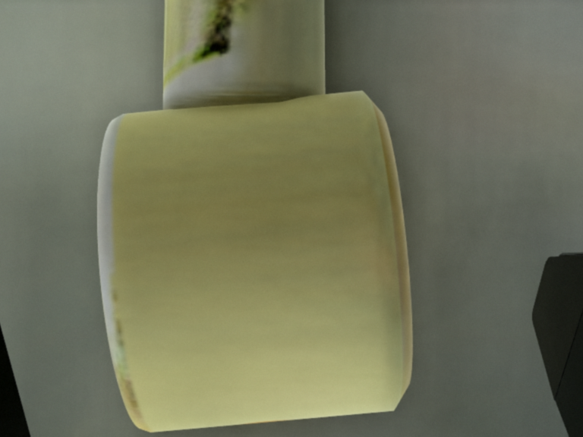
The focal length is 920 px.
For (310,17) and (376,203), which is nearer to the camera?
(376,203)

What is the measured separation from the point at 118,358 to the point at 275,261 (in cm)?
3.0

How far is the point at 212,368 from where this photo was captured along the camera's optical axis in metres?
0.15

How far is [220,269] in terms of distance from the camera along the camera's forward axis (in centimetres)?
14.4

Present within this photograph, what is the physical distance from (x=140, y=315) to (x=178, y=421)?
2.5 centimetres

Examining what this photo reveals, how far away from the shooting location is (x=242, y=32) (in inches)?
6.49

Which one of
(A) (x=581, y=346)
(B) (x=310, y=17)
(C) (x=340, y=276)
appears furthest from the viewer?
(B) (x=310, y=17)

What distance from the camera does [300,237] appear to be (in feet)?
0.47

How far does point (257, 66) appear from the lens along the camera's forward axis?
16.4cm

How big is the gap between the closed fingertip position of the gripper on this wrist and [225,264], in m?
0.03

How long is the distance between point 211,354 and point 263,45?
0.06 m

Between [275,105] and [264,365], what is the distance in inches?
1.79

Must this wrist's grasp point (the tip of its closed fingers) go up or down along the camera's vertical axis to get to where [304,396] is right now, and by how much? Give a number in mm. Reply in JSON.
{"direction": "down", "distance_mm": 26}

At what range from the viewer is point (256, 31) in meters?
0.17

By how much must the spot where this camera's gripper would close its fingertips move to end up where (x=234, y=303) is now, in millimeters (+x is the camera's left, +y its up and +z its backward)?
(4, -10, -25)

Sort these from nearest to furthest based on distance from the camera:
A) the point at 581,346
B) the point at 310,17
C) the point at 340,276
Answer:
the point at 581,346 < the point at 340,276 < the point at 310,17

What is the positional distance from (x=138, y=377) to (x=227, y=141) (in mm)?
41

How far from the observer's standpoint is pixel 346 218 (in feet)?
0.48

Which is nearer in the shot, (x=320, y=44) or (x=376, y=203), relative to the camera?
(x=376, y=203)

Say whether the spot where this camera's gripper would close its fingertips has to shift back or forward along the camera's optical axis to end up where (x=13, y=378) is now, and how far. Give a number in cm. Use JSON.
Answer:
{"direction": "back", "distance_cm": 10.2}

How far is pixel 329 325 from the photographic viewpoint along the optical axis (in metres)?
0.15

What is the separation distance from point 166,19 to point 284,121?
0.04 meters

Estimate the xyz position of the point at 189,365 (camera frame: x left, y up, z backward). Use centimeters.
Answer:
(1.6, -2.4, -14.8)

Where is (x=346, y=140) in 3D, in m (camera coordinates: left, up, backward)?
(-0.009, 0.013, -0.151)

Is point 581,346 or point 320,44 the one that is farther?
point 320,44

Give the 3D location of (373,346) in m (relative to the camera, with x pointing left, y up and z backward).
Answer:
(-0.013, -0.020, -0.148)

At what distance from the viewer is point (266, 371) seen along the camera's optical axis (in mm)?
150
